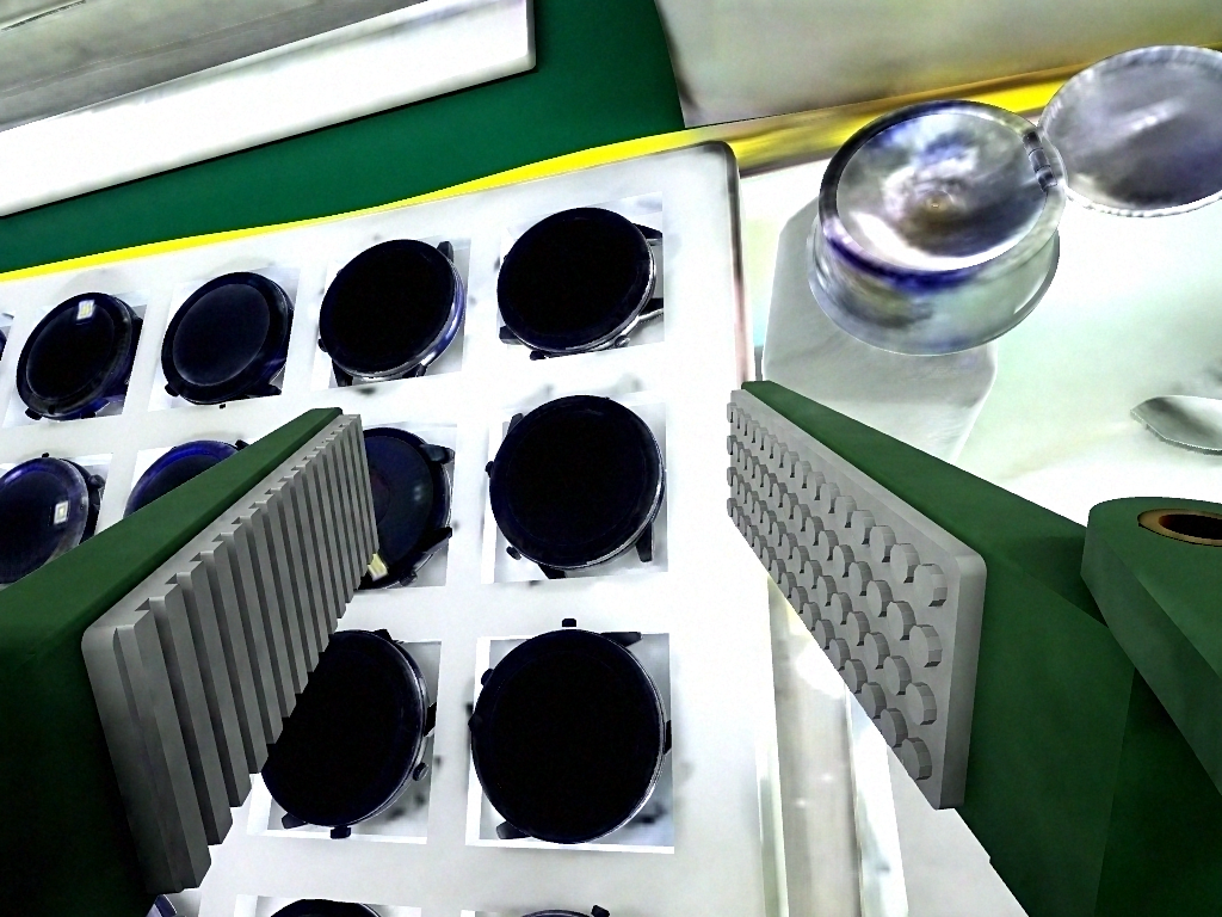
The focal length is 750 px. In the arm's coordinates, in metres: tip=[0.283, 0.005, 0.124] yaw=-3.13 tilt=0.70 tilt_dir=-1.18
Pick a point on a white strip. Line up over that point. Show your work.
White strip: pixel (106, 157)
Going straight down, the gripper lands at: (663, 572)
Gap right in the image ~ -0.268 m
Gap up in the image ~ 0.261 m
Image right, in the arm's axes = (cos(yaw), sin(yaw)) = (cos(-3.13), sin(-3.13)) = (-1.000, -0.012)
Image up, in the arm's axes = (-sin(yaw), cos(yaw)) = (0.012, -1.000)
Move = gap right * image right + gap up * image up = -0.268 * (-1.000, -0.012) + 0.261 * (0.012, -1.000) = (0.271, -0.258) m
Target = tip + move = (0.283, 0.005) + (0.271, -0.258) = (0.554, -0.253) m
Distance to move = sqrt(0.271**2 + (-0.258)**2) = 0.374 m
Already lined up (within 0.02 m)? 0.374 >= 0.02, so no
